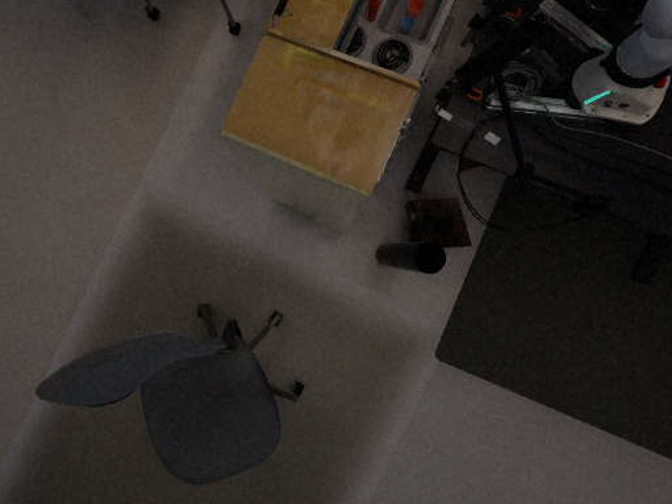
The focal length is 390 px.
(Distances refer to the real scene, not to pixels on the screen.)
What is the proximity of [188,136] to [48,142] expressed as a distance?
792 millimetres

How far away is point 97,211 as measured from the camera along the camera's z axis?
73.47 inches

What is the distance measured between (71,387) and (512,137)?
4.139 feet

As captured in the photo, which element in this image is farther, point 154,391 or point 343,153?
point 154,391

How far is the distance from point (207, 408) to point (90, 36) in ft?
6.581

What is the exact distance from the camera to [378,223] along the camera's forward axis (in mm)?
1912

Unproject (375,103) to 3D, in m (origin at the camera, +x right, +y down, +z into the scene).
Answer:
(0.083, -0.341, 0.915)

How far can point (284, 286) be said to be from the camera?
1.887 meters

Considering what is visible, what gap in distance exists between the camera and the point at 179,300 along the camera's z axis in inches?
73.50

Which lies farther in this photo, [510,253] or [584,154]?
[510,253]

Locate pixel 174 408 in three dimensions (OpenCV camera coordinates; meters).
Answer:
(-0.580, 0.558, 1.325)

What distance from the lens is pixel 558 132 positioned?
4.012 feet

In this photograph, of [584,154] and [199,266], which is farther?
[199,266]

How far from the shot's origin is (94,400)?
1053mm

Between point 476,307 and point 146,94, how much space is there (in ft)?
6.360

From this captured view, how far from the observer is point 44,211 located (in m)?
1.856

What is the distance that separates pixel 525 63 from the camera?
122.6 centimetres

